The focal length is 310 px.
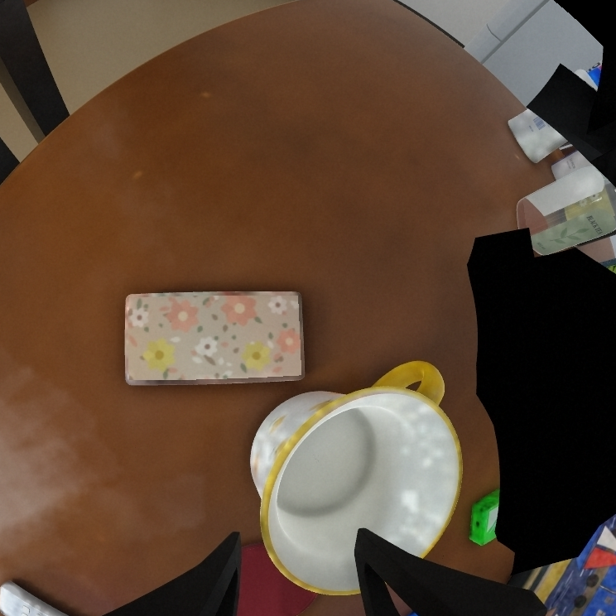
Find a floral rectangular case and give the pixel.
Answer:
(169, 342)

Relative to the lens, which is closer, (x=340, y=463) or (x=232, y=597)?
(x=232, y=597)

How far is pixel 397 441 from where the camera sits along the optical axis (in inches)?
6.61

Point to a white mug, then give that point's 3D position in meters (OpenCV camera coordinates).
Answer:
(383,469), at (0.052, 0.104, 0.180)

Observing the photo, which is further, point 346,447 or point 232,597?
point 346,447

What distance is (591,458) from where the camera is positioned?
11mm

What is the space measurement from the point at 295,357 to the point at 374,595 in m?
0.133

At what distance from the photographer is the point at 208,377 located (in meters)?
0.164

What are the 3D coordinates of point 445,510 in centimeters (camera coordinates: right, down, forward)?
(7.5, 9.9, 12.4)

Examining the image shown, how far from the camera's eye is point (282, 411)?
0.553 ft

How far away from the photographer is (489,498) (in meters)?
0.228

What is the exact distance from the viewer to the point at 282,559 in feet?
0.317

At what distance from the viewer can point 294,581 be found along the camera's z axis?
9.3 cm

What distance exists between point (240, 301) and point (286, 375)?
0.051 m

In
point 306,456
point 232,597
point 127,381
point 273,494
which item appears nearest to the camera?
point 232,597

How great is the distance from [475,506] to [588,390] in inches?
12.31

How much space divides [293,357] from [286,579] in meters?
0.169

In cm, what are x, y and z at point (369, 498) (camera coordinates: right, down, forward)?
(4.4, 12.2, 17.3)

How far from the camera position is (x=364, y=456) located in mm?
197
